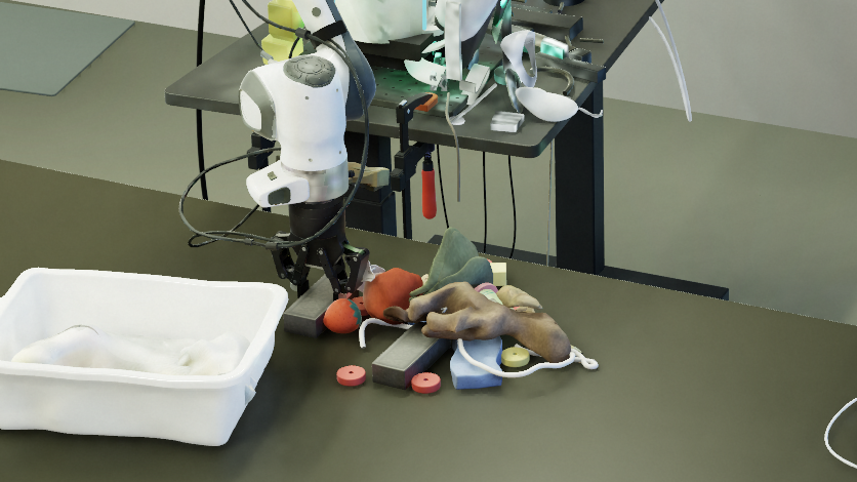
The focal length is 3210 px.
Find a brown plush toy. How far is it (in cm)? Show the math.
Pixel: (473, 315)
Edges: (412, 299), (562, 330)
Size in the image = sqrt((562 - 412)^2 + (330 - 299)^2) = 153 px
Real size ≈ 20.0 cm
Depth = focal length * real size / size in the image = 3210 * 20.0 / 153 = 419.6 cm
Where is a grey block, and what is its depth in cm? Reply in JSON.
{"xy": [395, 373], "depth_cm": 412.3}
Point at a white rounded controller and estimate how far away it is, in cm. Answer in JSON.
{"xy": [554, 106], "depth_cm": 460.7}
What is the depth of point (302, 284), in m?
4.300
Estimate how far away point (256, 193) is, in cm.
418.2
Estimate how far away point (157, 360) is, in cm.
409.8
